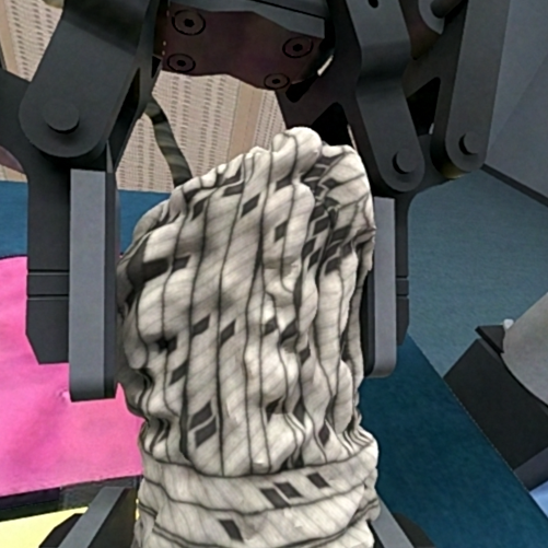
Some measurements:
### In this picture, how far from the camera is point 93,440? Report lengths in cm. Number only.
26.7

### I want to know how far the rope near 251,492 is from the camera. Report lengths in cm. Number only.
5.7

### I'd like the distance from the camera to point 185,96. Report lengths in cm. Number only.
101.7

